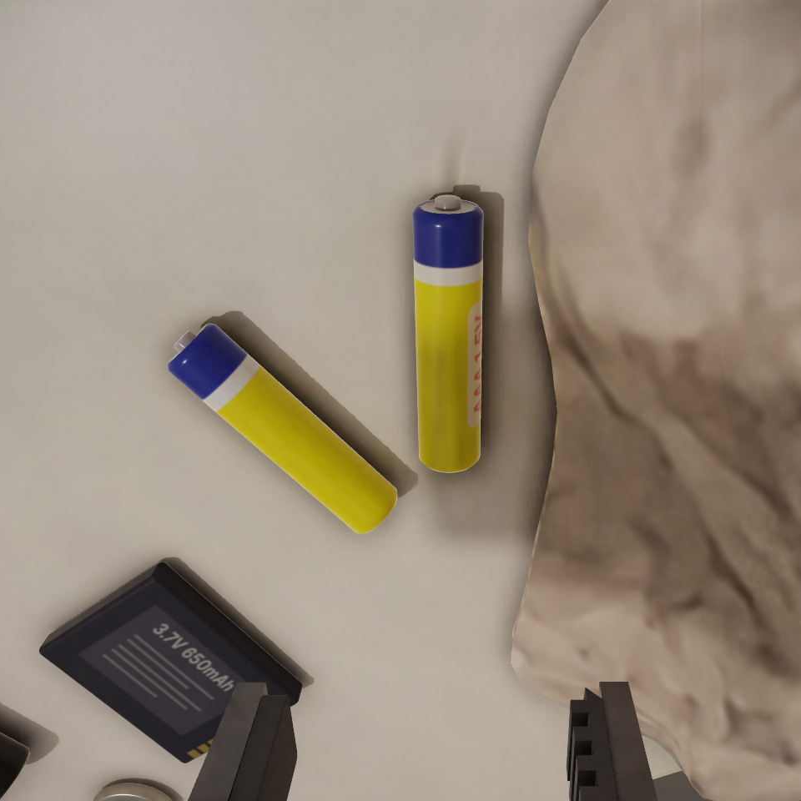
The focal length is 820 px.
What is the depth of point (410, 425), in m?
0.14
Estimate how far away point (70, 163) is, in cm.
12.2
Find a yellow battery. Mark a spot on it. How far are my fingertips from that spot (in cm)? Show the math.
Where the fingertips would meet: at (433, 723), depth ~ 10.4 cm
Yellow battery: at (459, 393), depth ~ 12.7 cm
Ahead = object depth - fingertip depth = 12.7 - 10.4 = 2.3 cm
Right of the fingertips ~ 0.2 cm
Down from the fingertips ~ -4.2 cm
Straight-line distance = sqrt(ahead**2 + right**2 + down**2) = sqrt(2.3**2 + 0.2**2 + (-4.2)**2) = 4.8 cm
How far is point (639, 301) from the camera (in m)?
0.11
